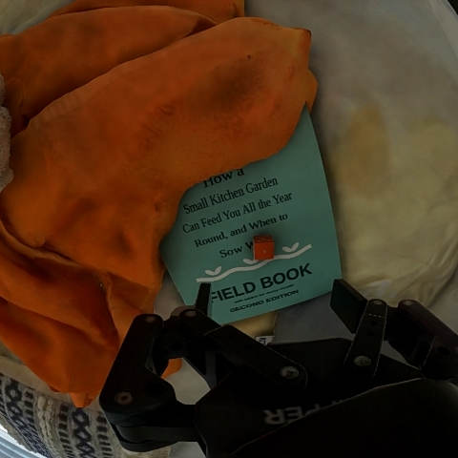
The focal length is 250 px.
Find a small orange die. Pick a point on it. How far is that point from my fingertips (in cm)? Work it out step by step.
Where the fingertips would meet: pixel (271, 288), depth ≈ 16.7 cm
Small orange die: pixel (265, 250), depth ≈ 20.0 cm
Ahead = object depth − fingertip depth = 20.0 − 16.7 = 3.3 cm
Right of the fingertips ≈ 0.1 cm
Down from the fingertips ≈ -2.4 cm
Distance = √(ahead² + right² + down²) = √(3.3² + 0.1² + (-2.4)²) = 4.1 cm
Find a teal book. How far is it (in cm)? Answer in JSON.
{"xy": [230, 227], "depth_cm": 21.0}
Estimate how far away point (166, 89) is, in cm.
11.5
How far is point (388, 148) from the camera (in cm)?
18.6
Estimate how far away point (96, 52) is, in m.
0.130
